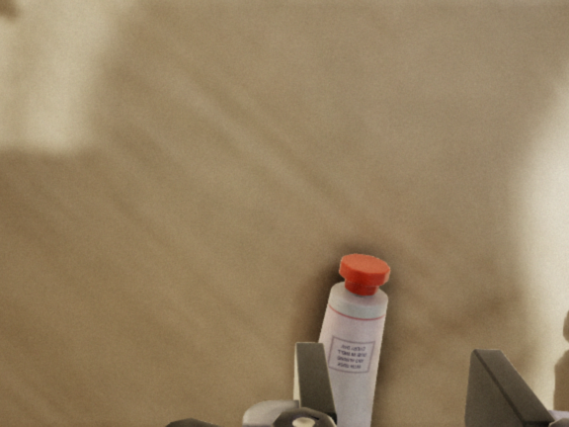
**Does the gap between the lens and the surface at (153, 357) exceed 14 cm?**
yes

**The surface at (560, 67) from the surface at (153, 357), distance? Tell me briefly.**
Roughly 17.4 cm in a straight line.

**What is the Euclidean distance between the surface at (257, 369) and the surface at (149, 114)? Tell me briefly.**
10.0 cm or so.

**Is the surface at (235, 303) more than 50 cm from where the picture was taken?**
no

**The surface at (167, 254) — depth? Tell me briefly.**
Around 23.0 cm.

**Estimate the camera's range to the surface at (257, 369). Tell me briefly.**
Roughly 23.9 cm from the viewpoint.

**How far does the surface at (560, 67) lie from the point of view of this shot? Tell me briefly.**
The surface at (560, 67) sits about 21.5 cm away.

